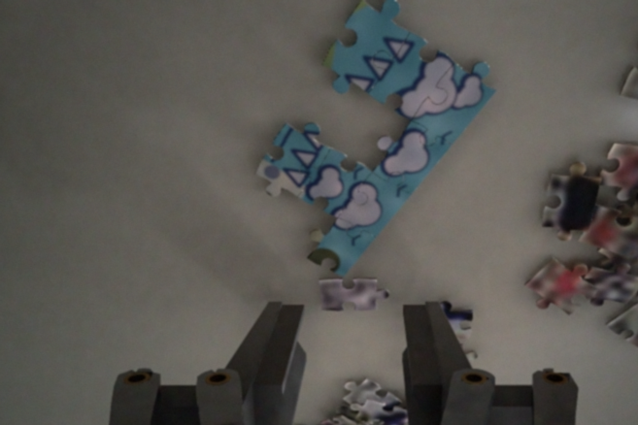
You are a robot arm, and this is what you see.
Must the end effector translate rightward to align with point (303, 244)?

no

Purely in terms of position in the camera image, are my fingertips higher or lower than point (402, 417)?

higher

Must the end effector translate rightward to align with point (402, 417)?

yes

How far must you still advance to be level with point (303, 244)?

~7 millimetres

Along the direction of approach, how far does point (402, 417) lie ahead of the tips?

~30 millimetres

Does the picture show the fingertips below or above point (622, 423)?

above

